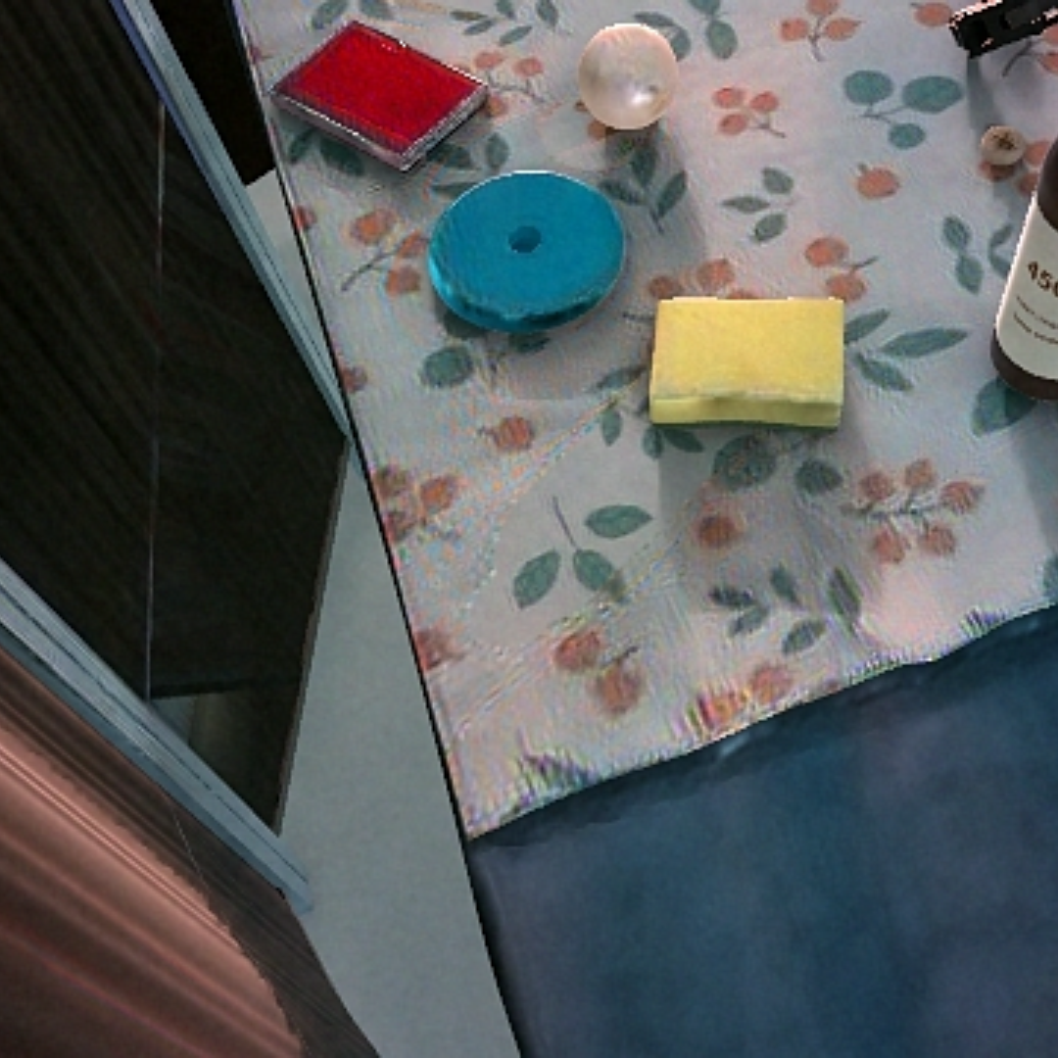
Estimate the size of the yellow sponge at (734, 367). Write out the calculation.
Actual size ≈ 10.0 cm
Edges: (652, 367), (843, 367)
Apparent size = 843 − 652 = 191 px
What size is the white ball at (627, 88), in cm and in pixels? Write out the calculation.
Actual size ≈ 6.0 cm
Edges: (627, 23), (627, 128)
Apparent size = 128 − 23 = 105 px
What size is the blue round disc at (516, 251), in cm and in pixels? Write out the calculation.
Actual size ≈ 11.7 cm
Edges: (429, 251), (625, 251)
Apparent size = 625 − 429 = 196 px
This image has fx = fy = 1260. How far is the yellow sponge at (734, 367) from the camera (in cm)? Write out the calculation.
Distance from the camera = focal length × actual size ÷ apparent size = 1260 × 10.0 ÷ 191 = 66.0 cm
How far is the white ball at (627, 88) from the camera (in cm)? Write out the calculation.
Distance from the camera = focal length × actual size ÷ apparent size = 1260 × 6.0 ÷ 105 = 72.0 cm
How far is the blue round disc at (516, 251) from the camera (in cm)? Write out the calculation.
Distance from the camera = focal length × actual size ÷ apparent size = 1260 × 11.7 ÷ 196 = 75.2 cm
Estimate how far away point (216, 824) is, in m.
1.034
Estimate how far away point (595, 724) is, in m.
0.610
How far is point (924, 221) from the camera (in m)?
0.737
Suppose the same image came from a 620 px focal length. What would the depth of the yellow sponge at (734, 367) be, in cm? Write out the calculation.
Distance from the camera = focal length × actual size ÷ apparent size = 620 × 10.0 ÷ 191 = 32.5 cm
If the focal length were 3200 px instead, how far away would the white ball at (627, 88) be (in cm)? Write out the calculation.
Distance from the camera = focal length × actual size ÷ apparent size = 3200 × 6.0 ÷ 105 = 182.9 cm
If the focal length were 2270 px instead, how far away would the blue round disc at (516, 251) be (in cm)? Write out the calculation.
Distance from the camera = focal length × actual size ÷ apparent size = 2270 × 11.7 ÷ 196 = 135.5 cm
